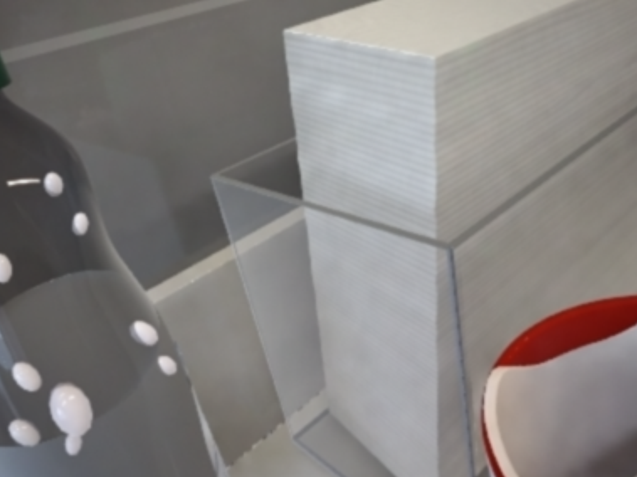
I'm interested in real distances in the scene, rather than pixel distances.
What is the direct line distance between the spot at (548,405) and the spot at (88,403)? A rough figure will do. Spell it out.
twelve centimetres

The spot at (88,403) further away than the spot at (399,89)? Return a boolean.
false

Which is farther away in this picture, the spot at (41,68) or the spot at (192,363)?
the spot at (192,363)

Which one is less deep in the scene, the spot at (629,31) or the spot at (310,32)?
the spot at (310,32)

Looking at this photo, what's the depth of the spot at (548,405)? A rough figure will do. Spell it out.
sixteen centimetres

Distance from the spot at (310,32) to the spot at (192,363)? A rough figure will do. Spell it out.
fifteen centimetres

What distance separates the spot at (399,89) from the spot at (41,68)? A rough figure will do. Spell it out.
twelve centimetres

